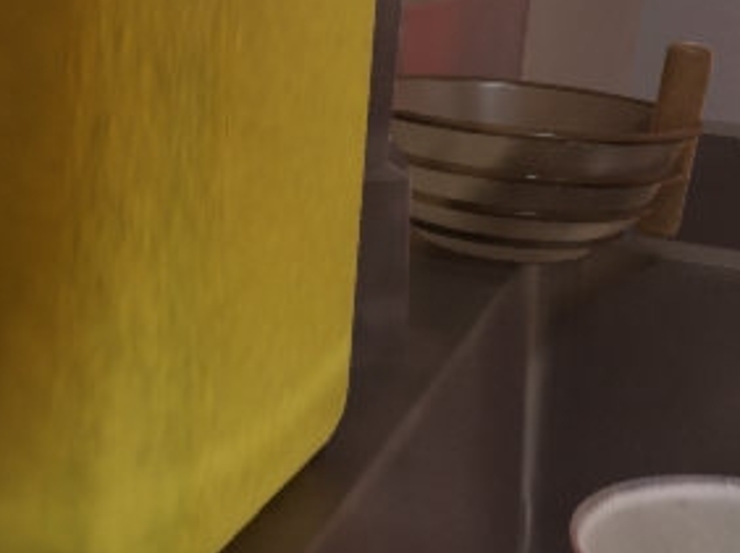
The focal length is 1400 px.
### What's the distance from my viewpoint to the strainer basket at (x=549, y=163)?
Around 60.2 cm.

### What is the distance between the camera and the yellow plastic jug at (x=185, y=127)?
About 27.3 cm from the camera.

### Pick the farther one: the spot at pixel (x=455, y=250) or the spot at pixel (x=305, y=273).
I think the spot at pixel (x=455, y=250).

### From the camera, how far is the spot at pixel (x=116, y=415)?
The spot at pixel (x=116, y=415) sits about 28.3 cm away.

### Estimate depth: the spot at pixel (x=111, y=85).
Somewhere near 26.6 cm.

